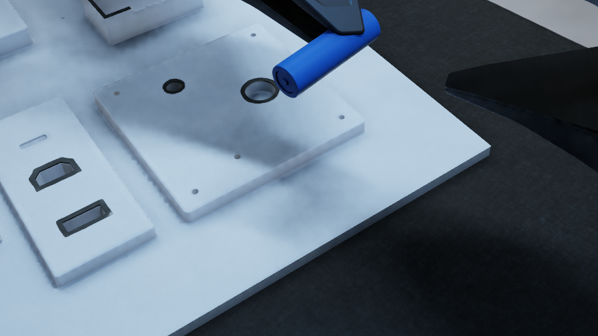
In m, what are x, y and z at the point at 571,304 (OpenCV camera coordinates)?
(0.125, 0.063, 0.348)

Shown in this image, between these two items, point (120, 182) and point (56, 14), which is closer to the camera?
point (120, 182)

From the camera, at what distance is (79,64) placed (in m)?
0.466

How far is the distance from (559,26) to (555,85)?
5.105ft

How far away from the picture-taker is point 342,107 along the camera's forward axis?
420 mm

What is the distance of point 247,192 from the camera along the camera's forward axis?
0.390 m

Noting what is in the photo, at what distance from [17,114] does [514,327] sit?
28.2 cm

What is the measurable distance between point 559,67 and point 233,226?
0.181 metres

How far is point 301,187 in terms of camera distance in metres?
0.393

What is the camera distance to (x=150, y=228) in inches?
14.48

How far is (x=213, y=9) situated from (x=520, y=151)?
21.8 cm

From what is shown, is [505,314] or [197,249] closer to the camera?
[505,314]

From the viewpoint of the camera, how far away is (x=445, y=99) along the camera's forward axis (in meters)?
0.445

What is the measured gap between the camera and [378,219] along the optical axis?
38.5 cm

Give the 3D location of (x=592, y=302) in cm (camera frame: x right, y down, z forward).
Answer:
(13.5, 6.2, 34.9)

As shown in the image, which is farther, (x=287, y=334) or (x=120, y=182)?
(x=120, y=182)

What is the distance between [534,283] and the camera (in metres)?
0.357

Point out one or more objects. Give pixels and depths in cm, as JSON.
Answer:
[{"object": "blue rod", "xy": [310, 55], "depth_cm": 29.9}]
